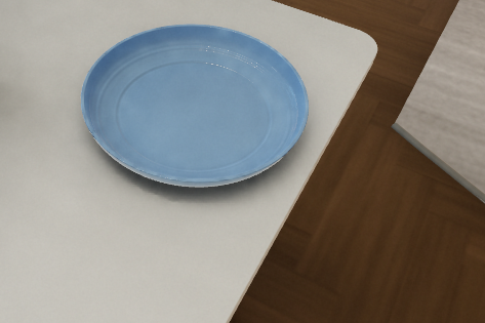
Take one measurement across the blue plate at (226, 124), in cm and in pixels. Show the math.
Actual span ≈ 19.6 cm
Edges: (81, 105), (308, 105)
Span in the image = 308 - 81 = 227 px
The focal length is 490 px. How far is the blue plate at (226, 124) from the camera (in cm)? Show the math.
Depth = focal length × actual span / span in the image = 490 × 19.6 / 227 = 42.3 cm
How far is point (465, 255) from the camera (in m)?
1.25
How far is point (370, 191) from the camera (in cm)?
135.9
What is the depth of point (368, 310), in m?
1.15
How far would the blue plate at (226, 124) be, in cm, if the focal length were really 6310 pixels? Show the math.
Depth = focal length × actual span / span in the image = 6310 × 19.6 / 227 = 544.8 cm
